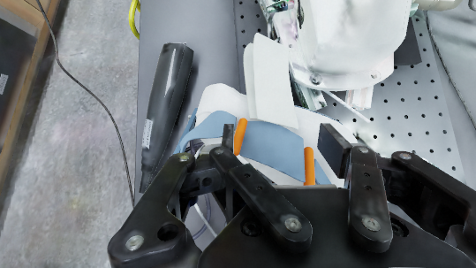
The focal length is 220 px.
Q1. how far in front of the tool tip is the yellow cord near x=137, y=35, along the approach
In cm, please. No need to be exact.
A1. 33 centimeters.

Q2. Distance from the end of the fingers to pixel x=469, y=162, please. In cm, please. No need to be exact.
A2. 35 centimeters.

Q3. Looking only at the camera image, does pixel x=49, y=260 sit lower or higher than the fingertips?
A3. Lower.

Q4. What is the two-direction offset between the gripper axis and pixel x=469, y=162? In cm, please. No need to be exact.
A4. Right by 31 centimeters, down by 11 centimeters.

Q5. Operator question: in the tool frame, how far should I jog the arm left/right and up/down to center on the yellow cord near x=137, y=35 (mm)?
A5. Left by 231 millimeters, up by 61 millimeters.

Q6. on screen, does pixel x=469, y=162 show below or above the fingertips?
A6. Below.

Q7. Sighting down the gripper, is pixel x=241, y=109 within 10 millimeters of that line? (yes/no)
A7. No.

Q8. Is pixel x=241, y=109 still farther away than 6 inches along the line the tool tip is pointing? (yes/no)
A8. No.

